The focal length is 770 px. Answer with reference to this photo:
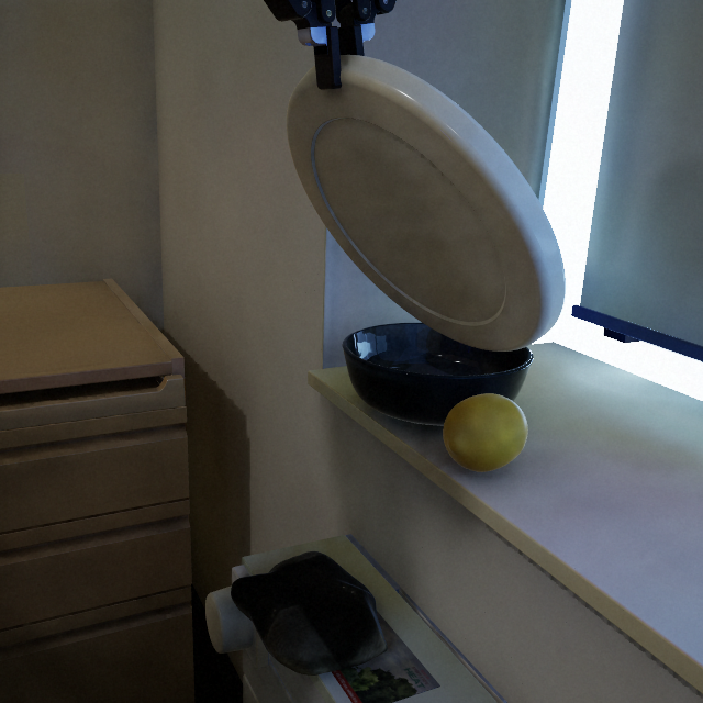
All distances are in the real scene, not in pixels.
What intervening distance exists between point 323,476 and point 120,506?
31.3 centimetres

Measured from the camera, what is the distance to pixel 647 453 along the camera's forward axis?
705mm

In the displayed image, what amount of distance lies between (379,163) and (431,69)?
1.215ft

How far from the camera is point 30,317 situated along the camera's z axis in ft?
4.064

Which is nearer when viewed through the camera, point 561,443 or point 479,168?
point 479,168

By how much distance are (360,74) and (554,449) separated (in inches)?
15.18

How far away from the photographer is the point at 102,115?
1.468 metres

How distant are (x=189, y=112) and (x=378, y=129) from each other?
0.880 meters

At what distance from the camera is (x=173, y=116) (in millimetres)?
1402

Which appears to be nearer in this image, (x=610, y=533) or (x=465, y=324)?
(x=610, y=533)

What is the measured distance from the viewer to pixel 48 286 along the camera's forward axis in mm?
1458

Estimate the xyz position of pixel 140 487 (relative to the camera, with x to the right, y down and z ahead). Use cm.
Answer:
(-29.1, 18.7, 106.0)

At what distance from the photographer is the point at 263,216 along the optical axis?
1.034 meters

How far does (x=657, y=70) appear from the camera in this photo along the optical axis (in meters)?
0.888

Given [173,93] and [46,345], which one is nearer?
[46,345]

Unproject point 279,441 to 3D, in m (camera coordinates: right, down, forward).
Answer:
(-0.099, 0.123, 1.062)

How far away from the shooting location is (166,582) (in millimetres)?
1121
